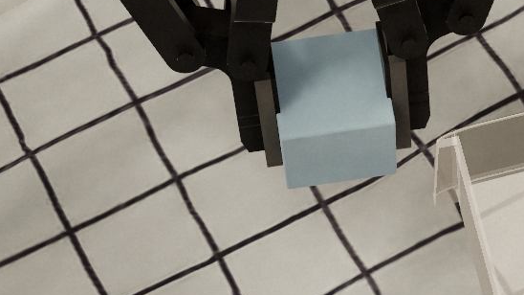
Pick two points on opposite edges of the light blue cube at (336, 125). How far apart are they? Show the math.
True size ≈ 4.8 cm
Opposite edges: (323, 35), (344, 180)
Size in the image = sqrt((344 - 323)^2 + (180 - 35)^2) = 147 px
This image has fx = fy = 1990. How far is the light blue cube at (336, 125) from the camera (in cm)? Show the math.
Depth = focal length * true size / size in the image = 1990 * 4.8 / 147 = 65.0 cm
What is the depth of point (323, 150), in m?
0.620
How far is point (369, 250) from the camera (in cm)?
80.5
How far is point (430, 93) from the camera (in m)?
0.844
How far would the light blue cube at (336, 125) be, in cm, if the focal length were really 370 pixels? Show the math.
Depth = focal length * true size / size in the image = 370 * 4.8 / 147 = 12.1 cm
